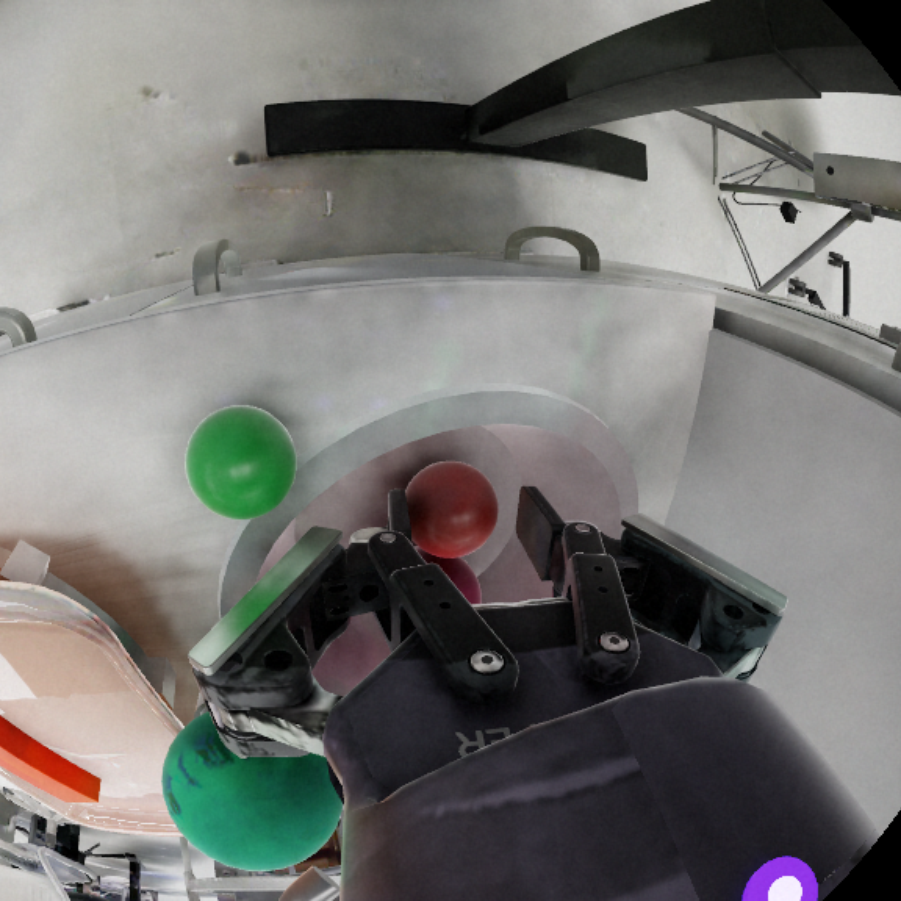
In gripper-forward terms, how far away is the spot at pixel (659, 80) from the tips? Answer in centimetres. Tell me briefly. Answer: 9.9 cm or so.
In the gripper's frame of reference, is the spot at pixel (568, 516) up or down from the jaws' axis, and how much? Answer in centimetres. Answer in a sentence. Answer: For the arm to point straight at the spot at pixel (568, 516), its up/down shift in the gripper frame is 1.2 cm down.
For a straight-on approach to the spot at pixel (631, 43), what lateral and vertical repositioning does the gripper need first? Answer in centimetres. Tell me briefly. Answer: 14.9 cm to the right and 30.6 cm up, roughly.
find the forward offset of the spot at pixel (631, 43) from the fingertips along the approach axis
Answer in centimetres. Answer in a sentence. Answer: That'd be 10.1 cm.
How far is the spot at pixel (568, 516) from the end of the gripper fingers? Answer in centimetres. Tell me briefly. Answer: My estimate: 5.6 cm.
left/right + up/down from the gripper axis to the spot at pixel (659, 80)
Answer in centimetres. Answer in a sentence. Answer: To line the gripper up with the spot at pixel (659, 80) in its own frame, it should move 16.7 cm to the right and 27.4 cm up.
